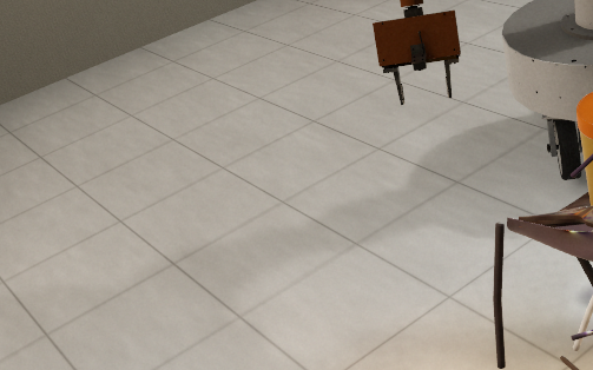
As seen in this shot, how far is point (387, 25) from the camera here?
5.478 feet

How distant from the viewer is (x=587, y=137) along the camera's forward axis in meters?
1.447

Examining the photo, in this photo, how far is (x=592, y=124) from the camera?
4.662ft

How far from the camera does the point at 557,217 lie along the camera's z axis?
1.492 m

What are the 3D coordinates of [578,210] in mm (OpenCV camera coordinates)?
(480, 43, 1482)

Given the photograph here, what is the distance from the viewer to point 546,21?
216.6 centimetres

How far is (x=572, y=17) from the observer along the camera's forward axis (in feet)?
6.980

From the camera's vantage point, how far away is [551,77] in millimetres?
1978

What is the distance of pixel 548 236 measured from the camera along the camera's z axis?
1510 mm

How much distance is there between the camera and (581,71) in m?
1.918
